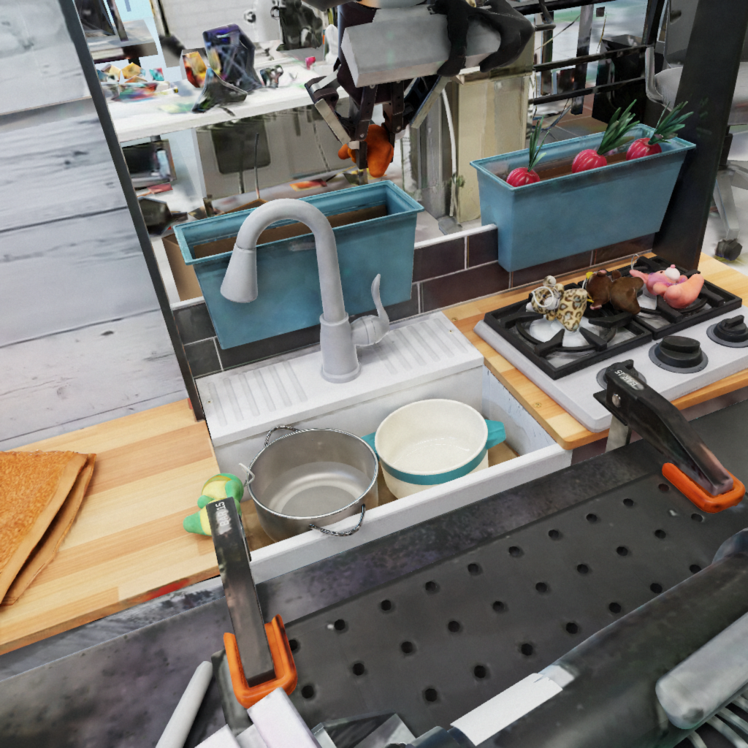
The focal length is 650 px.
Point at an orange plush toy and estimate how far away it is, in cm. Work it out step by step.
Pixel: (380, 157)
Edges: (376, 124), (381, 176)
Apparent size = sqrt((381 - 376)^2 + (176 - 124)^2) = 52 px
Real size: about 5.1 cm
Distance = focal length * real size / apparent size = 650 * 5.1 / 52 = 63.7 cm
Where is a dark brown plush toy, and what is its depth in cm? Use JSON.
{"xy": [613, 286], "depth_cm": 74.6}
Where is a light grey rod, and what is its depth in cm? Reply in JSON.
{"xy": [185, 708], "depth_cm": 29.8}
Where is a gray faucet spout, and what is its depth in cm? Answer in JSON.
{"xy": [245, 265], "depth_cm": 63.5}
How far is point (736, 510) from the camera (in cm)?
36.1
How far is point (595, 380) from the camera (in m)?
0.691
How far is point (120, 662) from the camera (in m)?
0.331
